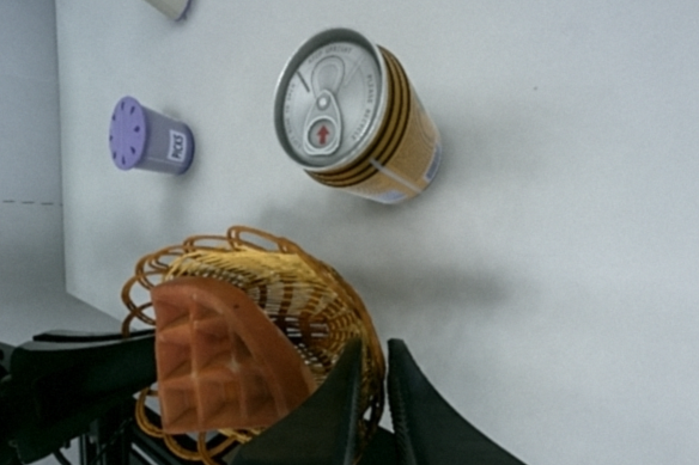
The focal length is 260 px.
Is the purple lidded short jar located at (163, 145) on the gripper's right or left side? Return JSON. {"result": "left"}
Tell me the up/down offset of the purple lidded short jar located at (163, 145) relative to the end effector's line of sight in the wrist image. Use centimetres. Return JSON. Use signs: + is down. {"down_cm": -11.0}
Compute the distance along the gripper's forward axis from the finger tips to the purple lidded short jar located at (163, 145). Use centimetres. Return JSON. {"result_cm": 18.5}
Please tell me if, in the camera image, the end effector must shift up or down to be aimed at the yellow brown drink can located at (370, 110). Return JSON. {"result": "up"}
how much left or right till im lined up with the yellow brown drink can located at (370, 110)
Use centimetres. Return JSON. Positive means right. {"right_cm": -0.4}
